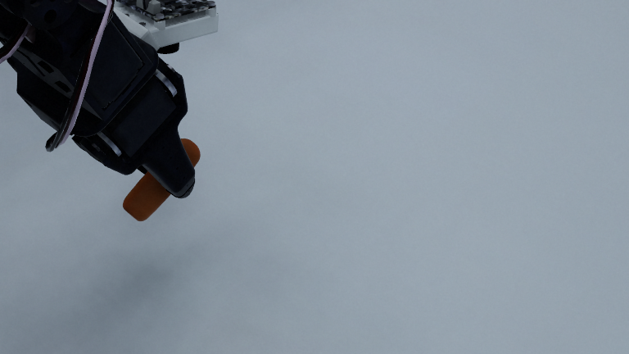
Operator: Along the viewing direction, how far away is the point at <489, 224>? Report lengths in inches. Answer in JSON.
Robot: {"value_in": 23.6}
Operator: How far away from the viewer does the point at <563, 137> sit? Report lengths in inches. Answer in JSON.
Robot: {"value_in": 25.7}
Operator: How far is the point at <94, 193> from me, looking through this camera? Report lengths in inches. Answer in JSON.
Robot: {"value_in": 24.1}
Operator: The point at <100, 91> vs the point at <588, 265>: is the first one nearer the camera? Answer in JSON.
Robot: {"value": true}
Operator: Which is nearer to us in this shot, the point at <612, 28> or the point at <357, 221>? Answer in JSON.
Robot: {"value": "point at <357, 221>"}
